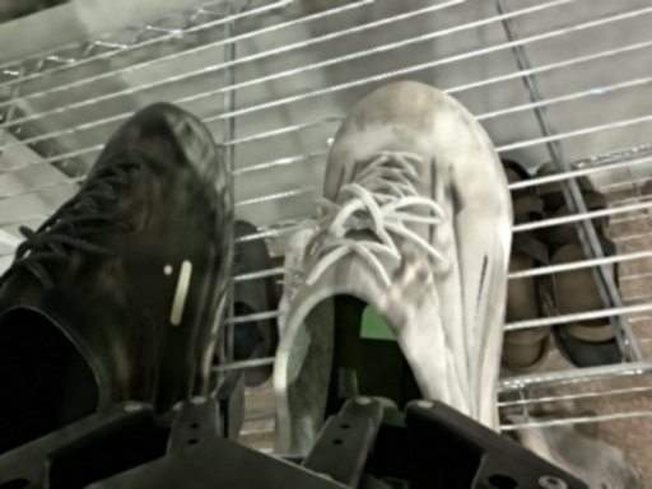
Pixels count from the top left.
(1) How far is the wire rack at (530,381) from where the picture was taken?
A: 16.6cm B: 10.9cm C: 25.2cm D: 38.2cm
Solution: C: 25.2cm
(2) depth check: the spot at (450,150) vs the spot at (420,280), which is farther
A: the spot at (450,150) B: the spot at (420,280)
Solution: A: the spot at (450,150)
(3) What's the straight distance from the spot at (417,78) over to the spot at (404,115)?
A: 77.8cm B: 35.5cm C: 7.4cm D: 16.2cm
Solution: B: 35.5cm
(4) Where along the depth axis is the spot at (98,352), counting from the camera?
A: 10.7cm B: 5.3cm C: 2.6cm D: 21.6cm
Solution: D: 21.6cm
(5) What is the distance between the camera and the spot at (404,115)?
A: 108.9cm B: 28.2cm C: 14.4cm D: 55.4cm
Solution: B: 28.2cm
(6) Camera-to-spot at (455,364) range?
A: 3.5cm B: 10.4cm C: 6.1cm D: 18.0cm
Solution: D: 18.0cm
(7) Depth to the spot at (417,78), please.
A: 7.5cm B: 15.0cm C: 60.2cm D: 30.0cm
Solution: C: 60.2cm
